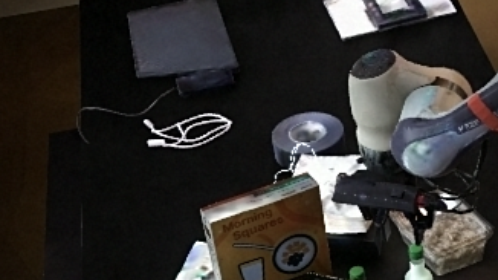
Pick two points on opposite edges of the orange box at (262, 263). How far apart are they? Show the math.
Physical size ≈ 20.1 cm
Edges: (215, 275), (328, 247)
Size in pixels = √((328 − 215)² + (275 − 247)²) = 116 px
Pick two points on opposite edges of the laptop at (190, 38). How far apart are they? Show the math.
Physical size ≈ 23.3 cm
Edges: (133, 47), (227, 33)
Size in pixels = √((227 − 133)² + (47 − 33)²) = 95 px
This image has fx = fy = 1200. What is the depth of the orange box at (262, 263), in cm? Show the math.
Depth = focal length × physical size ÷ size in pixels = 1200 × 20.1 ÷ 116 = 207.9 cm
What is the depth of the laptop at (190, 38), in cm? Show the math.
Depth = focal length × physical size ÷ size in pixels = 1200 × 23.3 ÷ 95 = 294.3 cm
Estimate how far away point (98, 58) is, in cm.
296.7
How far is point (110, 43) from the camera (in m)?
3.019
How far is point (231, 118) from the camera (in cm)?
271.3
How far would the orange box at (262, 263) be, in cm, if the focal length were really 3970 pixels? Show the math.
Depth = focal length × physical size ÷ size in pixels = 3970 × 20.1 ÷ 116 = 687.9 cm
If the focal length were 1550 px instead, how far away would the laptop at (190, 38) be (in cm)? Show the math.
Depth = focal length × physical size ÷ size in pixels = 1550 × 23.3 ÷ 95 = 380.2 cm
